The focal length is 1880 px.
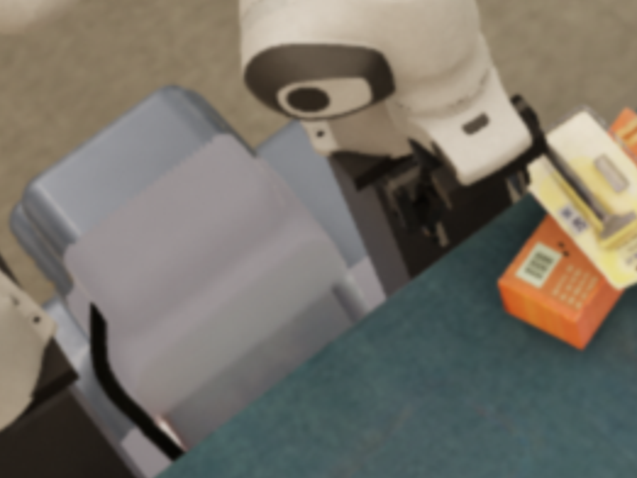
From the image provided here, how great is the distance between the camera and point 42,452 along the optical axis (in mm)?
1900

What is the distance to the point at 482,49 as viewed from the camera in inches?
55.86

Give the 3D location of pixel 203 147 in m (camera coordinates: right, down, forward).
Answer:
(-0.117, -0.094, 1.942)

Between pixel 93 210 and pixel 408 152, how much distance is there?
32.6 centimetres

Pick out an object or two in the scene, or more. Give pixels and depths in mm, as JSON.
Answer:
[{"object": "razor blister pack", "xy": [623, 240], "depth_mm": 1698}]

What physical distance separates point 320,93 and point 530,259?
1.428 feet

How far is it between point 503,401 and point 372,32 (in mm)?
507

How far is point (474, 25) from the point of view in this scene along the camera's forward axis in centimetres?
138.1

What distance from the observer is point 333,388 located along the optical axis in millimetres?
1789

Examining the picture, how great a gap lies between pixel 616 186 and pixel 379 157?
0.275 metres

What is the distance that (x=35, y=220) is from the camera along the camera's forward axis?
196.3 centimetres

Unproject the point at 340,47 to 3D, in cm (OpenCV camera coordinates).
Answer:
(1.6, -13.8, 135.8)

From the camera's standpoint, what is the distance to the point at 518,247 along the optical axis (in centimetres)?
182.2

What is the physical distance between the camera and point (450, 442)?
5.672 feet

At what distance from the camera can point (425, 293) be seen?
182.0 centimetres
